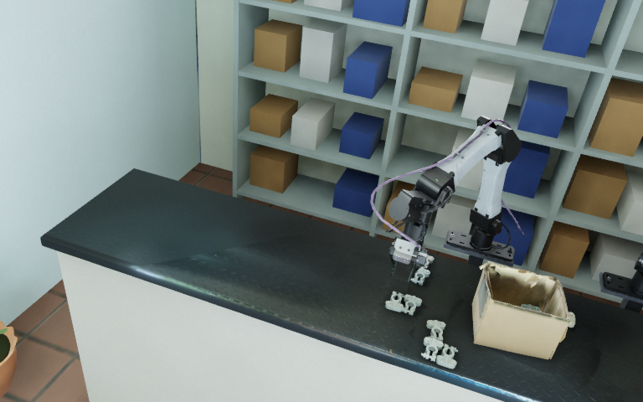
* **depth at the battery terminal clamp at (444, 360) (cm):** 131
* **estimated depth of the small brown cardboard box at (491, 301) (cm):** 130
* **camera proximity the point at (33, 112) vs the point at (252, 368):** point at (252, 368)
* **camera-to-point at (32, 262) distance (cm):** 259
